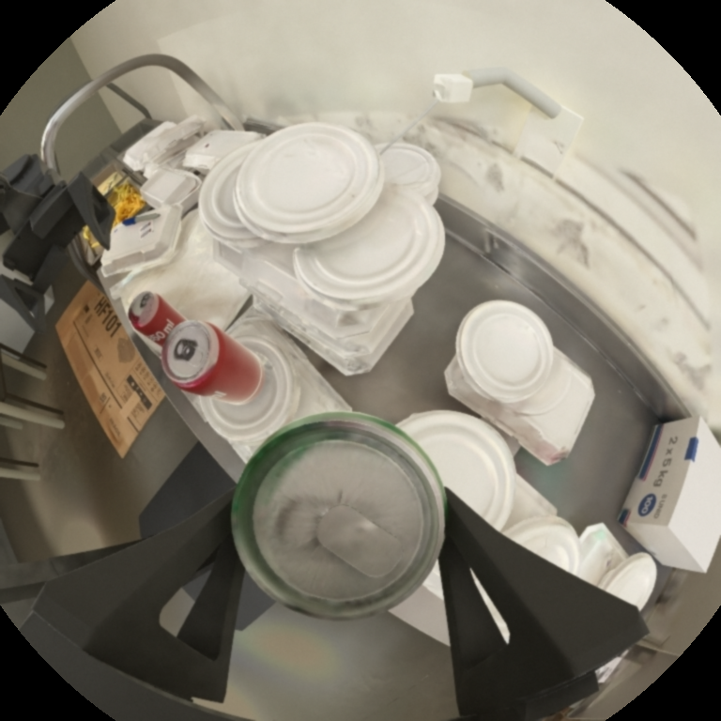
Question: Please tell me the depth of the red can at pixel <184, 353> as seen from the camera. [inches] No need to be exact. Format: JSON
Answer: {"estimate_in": 9}

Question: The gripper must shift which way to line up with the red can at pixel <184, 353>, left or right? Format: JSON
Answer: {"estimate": "left"}

